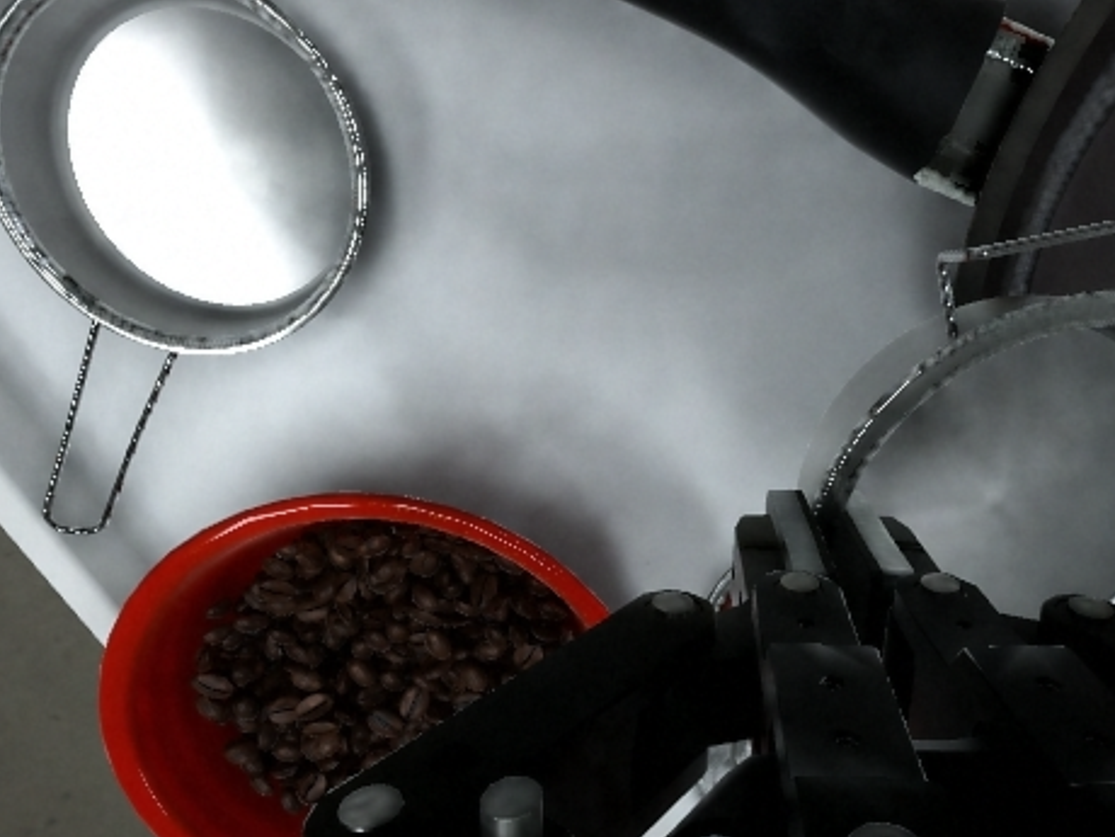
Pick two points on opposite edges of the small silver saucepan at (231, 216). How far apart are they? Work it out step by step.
Real size ≈ 9.6 cm
Edges: (22, 255), (370, 191)
Size in pixels = √((370 - 22)² + (255 - 191)²) = 354 px
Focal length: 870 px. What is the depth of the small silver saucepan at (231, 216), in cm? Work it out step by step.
Depth = focal length × real size / size in pixels = 870 × 9.6 / 354 = 23.6 cm
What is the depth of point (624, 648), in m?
0.107
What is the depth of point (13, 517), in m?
0.258
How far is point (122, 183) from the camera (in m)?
0.247
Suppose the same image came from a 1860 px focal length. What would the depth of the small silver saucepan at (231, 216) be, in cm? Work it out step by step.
Depth = focal length × real size / size in pixels = 1860 × 9.6 / 354 = 50.4 cm
